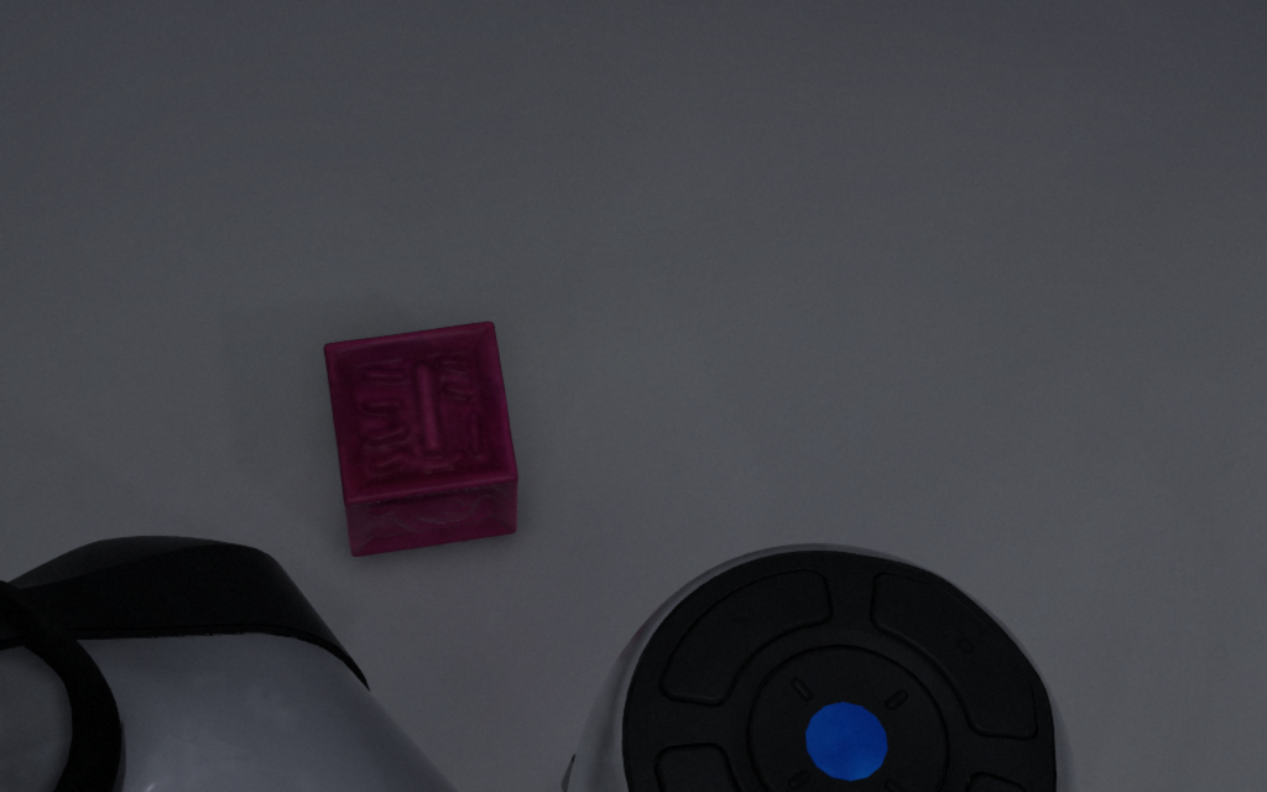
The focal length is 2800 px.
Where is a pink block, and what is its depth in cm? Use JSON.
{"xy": [399, 473], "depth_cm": 85.8}
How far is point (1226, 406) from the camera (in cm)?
93.0
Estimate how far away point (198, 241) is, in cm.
93.6
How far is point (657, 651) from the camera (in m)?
0.437
